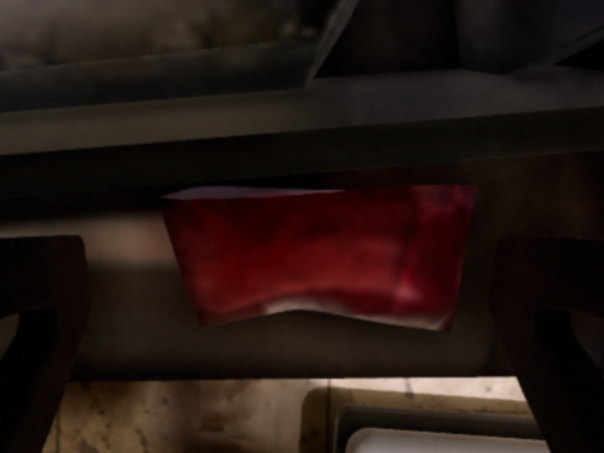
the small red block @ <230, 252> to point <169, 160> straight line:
2.5 centimetres
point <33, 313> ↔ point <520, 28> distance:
8.8 centimetres
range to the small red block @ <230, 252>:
7.4 centimetres
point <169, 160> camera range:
5.1 centimetres
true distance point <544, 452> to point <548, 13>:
88.5 centimetres
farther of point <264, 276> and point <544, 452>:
Point <544, 452>
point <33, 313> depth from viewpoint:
7.2 centimetres
